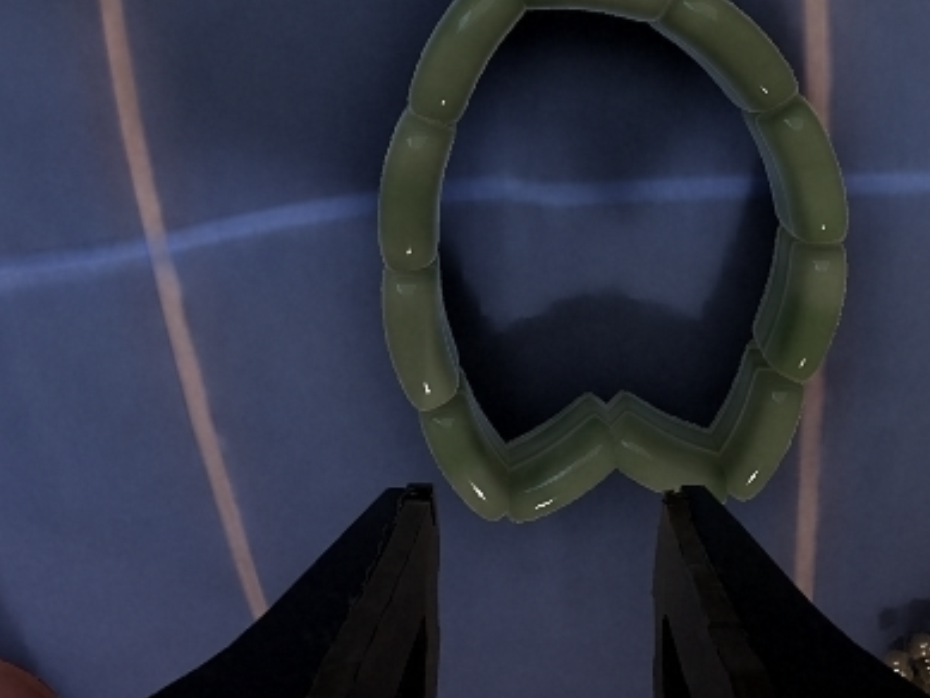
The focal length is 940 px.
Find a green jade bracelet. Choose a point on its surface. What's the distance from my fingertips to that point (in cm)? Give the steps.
Where the fingertips would meet: at (546, 533), depth ≈ 9.9 cm
Green jade bracelet: at (457, 417), depth ≈ 11.4 cm
Ahead = object depth − fingertip depth = 11.4 − 9.9 = 1.5 cm
Right of the fingertips ≈ -1.1 cm
Down from the fingertips ≈ -1.1 cm
Total distance = √(ahead² + right² + down²) = √(1.5² + (-1.1)² + (-1.1)²) = 2.2 cm
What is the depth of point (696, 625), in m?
0.070
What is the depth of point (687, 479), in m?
0.119
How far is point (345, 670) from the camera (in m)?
0.058
